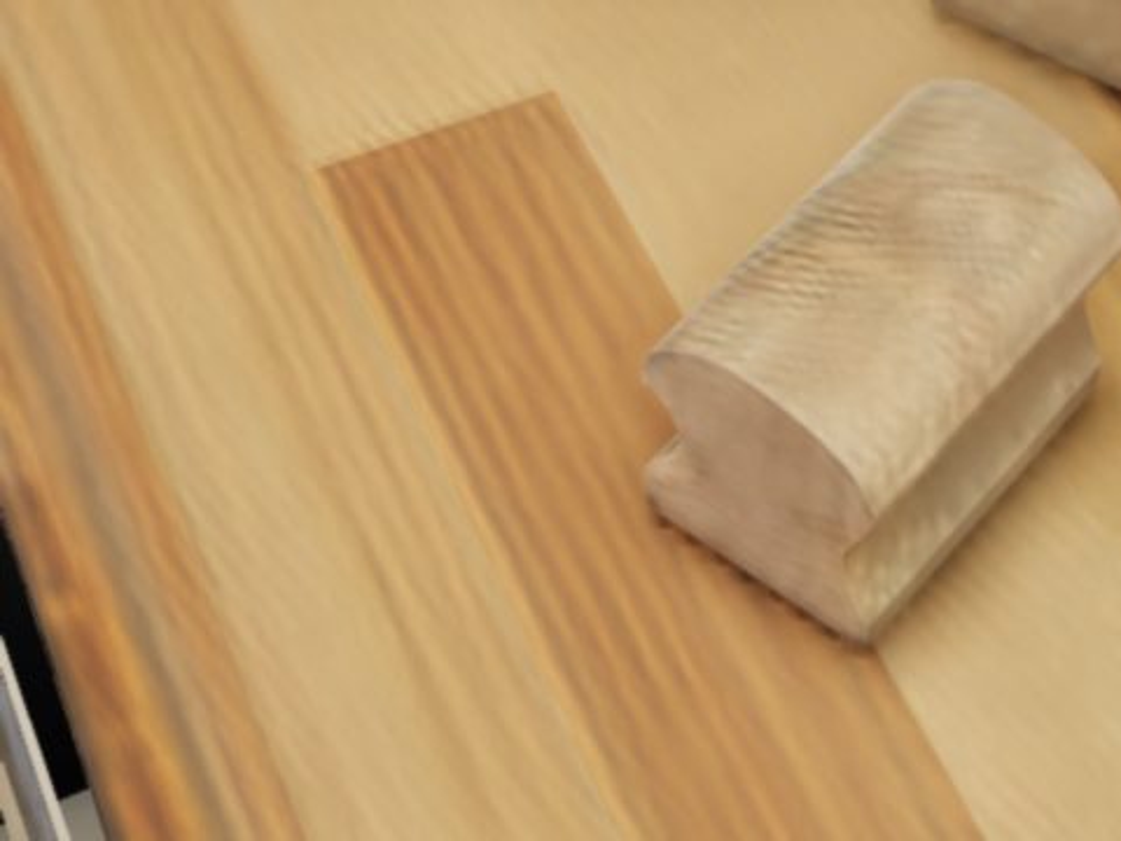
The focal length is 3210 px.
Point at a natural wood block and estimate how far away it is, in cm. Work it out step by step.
Location: (895, 377)
Endpoints: (714, 549), (1071, 143)
Apparent span = sqrt((1071 - 714)**2 + (549 - 143)**2) = 541 px
Physical span ~ 5.7 cm
Depth = focal length * physical span / apparent span = 3210 * 5.7 / 541 = 33.8 cm
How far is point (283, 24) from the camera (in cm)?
40.2
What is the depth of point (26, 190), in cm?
38.5
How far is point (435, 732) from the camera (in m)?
0.328
